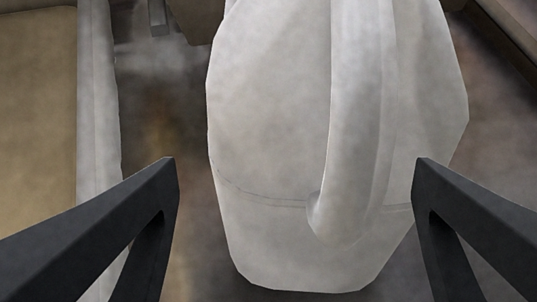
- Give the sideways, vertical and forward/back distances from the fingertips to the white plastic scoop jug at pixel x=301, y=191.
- Right: 0.4 centimetres, down: 4.5 centimetres, forward: 4.6 centimetres.
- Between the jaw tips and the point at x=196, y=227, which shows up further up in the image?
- The jaw tips.
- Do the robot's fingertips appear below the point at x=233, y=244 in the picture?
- No.
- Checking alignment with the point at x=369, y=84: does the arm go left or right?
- Right.
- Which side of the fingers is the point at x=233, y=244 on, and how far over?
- Left: 3.4 centimetres.
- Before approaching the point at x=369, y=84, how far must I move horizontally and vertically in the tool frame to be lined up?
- Right: 2.1 centimetres, up: 2.1 centimetres.
